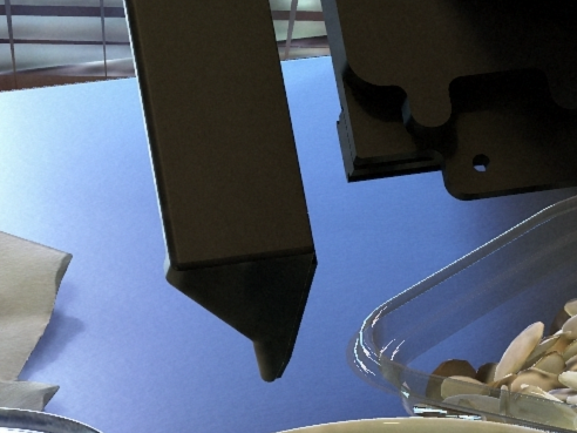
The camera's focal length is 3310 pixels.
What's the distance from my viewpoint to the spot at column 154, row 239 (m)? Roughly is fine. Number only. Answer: 1.04
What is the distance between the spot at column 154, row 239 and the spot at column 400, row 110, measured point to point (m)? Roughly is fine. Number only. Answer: 0.59
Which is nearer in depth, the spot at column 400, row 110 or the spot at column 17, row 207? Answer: spot at column 400, row 110
